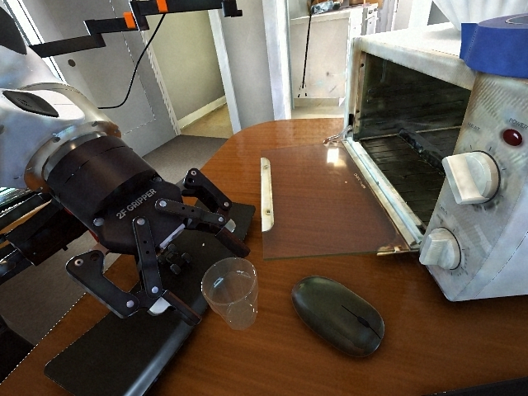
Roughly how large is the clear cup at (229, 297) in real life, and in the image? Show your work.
Physical size ≈ 6.6 cm
Opposite edges: (229, 257), (229, 326)
Size in the image = 326 - 257 = 69 px
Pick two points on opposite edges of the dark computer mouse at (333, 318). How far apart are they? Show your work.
Physical size ≈ 5.1 cm
Opposite edges: (321, 337), (352, 292)
Size in the image = √((352 - 321)² + (337 - 292)²) = 55 px
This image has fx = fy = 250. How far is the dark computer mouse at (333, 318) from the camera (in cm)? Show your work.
Distance = focal length × physical size / size in the image = 250 × 5.1 / 55 = 23.2 cm
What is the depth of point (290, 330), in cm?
24.8
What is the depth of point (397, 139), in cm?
47.8
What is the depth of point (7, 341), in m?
0.44
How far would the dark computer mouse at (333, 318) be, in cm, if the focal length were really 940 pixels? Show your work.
Distance = focal length × physical size / size in the image = 940 × 5.1 / 55 = 87.2 cm
